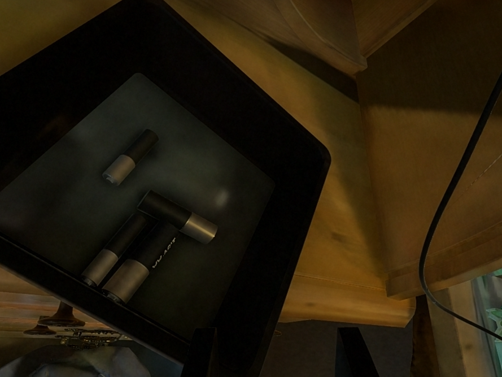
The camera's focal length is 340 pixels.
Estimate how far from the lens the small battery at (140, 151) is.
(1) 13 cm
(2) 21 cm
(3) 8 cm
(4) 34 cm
2
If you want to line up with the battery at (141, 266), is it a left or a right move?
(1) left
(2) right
1
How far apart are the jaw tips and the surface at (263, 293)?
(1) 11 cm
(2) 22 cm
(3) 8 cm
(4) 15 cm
3
